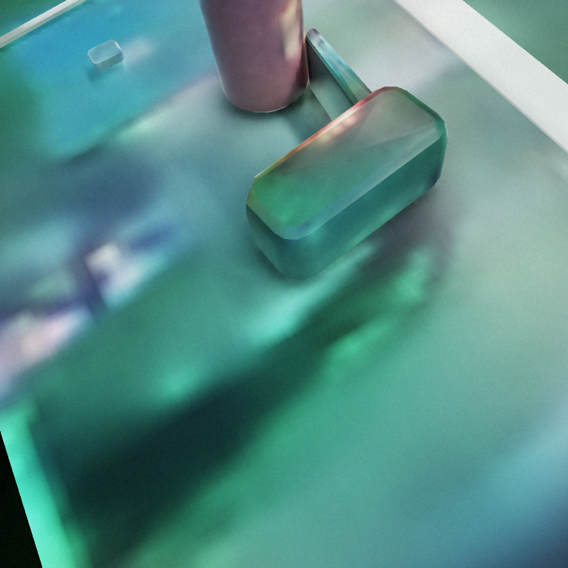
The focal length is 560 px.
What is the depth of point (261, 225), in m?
0.260
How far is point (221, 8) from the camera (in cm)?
28.0
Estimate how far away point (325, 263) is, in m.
0.278
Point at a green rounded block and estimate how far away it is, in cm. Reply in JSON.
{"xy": [383, 177], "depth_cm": 26.1}
